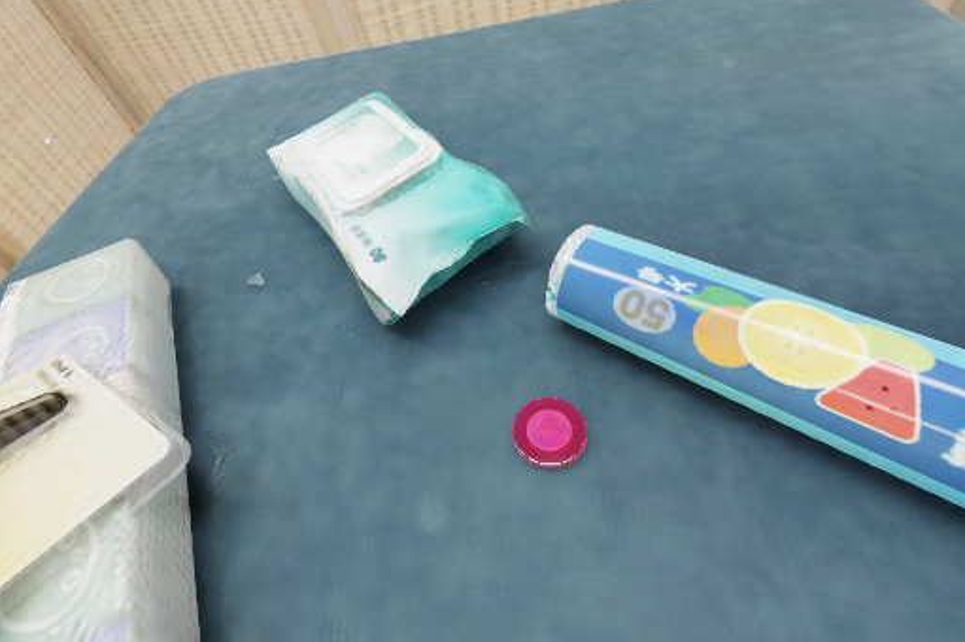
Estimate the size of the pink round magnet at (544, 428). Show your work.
Physical size ~ 3.0 cm
Opposite edges: (523, 407), (575, 459)
Size in the image = sqrt((575 - 523)**2 + (459 - 407)**2) = 74 px
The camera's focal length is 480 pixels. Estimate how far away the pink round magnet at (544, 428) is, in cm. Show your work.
Depth = focal length * physical size / size in the image = 480 * 3.0 / 74 = 19.5 cm
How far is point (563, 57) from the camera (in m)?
0.417
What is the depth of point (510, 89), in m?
0.399
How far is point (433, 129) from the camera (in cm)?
38.2
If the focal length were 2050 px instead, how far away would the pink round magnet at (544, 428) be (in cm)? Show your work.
Depth = focal length * physical size / size in the image = 2050 * 3.0 / 74 = 83.1 cm
